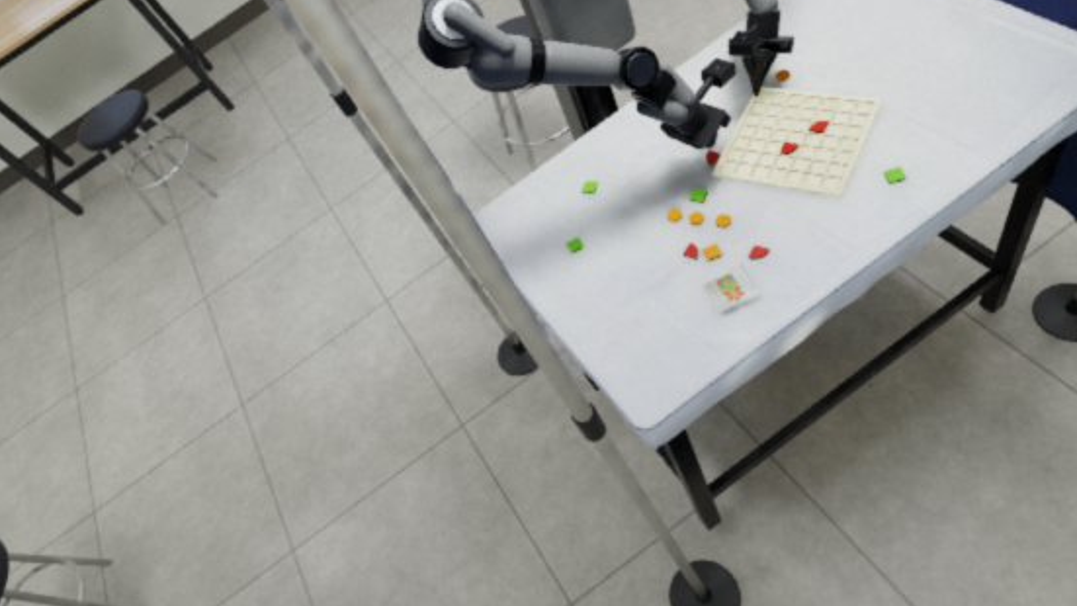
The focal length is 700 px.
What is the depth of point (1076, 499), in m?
1.457
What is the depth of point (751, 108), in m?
1.314
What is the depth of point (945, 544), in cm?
149.2
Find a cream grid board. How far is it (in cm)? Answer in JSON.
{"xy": [759, 151], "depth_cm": 125.0}
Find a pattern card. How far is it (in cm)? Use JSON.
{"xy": [722, 292], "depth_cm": 113.0}
